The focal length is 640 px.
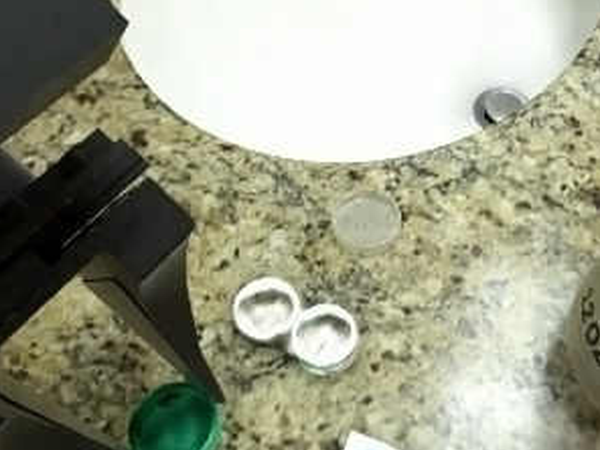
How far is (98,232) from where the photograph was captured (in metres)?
0.165

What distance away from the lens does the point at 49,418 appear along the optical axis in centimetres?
19.7

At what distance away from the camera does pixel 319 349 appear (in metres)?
0.309

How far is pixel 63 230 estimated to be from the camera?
17.0 centimetres

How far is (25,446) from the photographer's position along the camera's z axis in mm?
190

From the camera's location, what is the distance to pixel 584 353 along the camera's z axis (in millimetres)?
244

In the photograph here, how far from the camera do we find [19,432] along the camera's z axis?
182 millimetres
